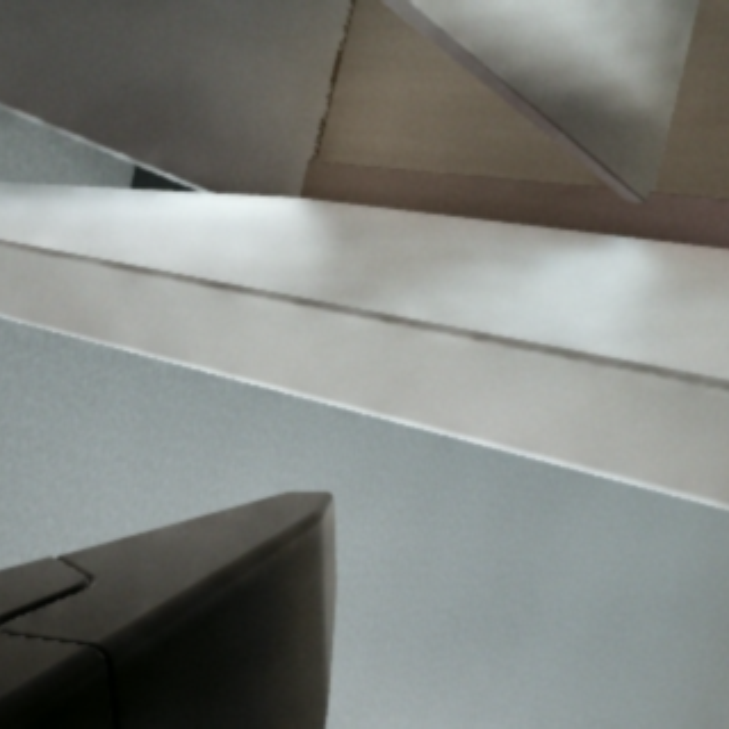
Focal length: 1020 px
Along its own axes, the gripper should go toward the surface at (23, 238) by 8cm to the left and 1cm up.
Relative to where the jaws point in the wrist view, the surface at (33, 14) is 4cm up.
The surface at (185, 160) is located 42cm from the end effector's fingertips.
Lining my fingers up with the surface at (33, 14) takes a sideways move of 16cm to the left.
